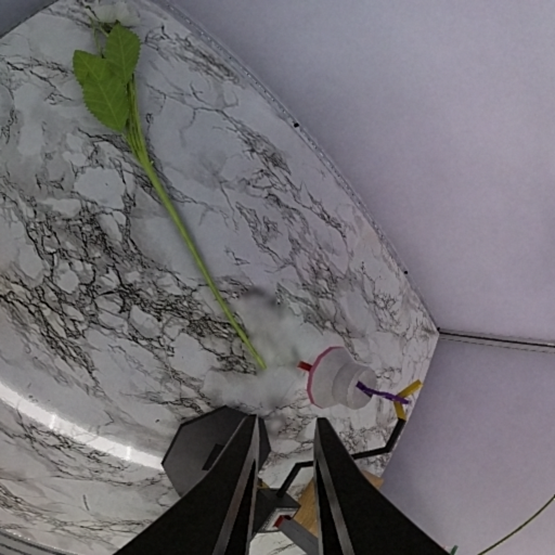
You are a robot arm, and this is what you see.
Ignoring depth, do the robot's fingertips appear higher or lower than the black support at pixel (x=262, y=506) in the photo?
higher
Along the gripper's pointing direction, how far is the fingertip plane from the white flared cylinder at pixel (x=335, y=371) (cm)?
13.4 centimetres
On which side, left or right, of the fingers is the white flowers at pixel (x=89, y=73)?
left
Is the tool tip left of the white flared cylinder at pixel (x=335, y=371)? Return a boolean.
true
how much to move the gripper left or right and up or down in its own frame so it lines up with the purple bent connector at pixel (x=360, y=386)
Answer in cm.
7.1 centimetres right, then 9.9 centimetres down
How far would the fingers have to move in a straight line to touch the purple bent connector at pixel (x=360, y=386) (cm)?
17.1 centimetres
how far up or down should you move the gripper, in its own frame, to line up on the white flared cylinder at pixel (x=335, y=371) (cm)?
9.1 centimetres down
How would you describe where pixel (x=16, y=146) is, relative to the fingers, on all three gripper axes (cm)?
26.5 centimetres left, then 14.3 centimetres up, then 13.0 centimetres forward
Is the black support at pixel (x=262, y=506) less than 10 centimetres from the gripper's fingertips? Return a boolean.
false
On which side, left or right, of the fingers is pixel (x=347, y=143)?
right
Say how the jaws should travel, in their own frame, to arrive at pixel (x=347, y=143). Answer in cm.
9.8 centimetres right, then 13.3 centimetres up, then 38.7 centimetres forward
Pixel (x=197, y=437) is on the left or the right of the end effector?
left
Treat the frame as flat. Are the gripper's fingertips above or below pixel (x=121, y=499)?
above
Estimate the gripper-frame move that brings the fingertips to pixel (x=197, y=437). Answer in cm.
10.2 centimetres left, then 19.9 centimetres down, then 12.4 centimetres forward
